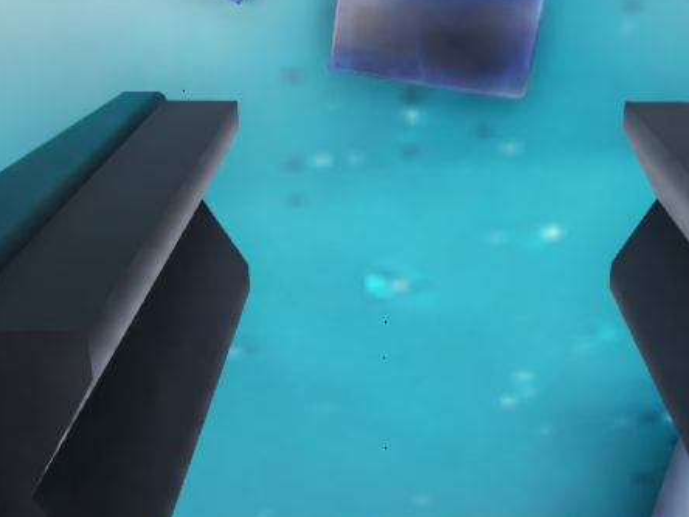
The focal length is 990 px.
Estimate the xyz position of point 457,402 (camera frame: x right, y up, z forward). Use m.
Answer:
(0.018, -0.023, 0.159)

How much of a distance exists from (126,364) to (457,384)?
89 mm

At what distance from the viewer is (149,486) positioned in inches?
2.80

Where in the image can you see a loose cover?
(461, 33)

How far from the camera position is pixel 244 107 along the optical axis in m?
0.142

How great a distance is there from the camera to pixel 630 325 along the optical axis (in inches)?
3.91

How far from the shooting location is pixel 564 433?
0.524ft

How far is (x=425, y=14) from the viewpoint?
0.432 ft

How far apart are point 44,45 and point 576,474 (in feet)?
0.347

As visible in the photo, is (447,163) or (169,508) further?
(447,163)

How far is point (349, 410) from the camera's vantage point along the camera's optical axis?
160 millimetres

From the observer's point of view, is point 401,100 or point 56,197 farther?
point 401,100

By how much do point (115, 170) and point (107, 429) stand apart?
23 mm

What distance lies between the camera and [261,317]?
0.155 meters

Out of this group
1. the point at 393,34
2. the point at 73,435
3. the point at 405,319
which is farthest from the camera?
the point at 405,319

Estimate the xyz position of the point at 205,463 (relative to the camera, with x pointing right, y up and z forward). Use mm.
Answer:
(-23, -34, 166)

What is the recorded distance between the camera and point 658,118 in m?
0.095

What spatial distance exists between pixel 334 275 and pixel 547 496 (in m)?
0.054
